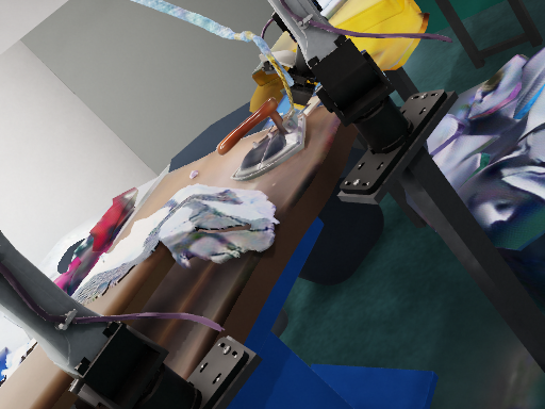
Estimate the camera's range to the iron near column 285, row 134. About 108.2 cm.
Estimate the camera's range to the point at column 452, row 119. About 133.5 cm.
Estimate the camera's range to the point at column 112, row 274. About 91.8 cm.
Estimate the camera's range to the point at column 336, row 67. About 71.9 cm.
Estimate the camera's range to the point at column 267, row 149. About 108.2 cm.
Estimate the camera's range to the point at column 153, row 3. About 106.8 cm.
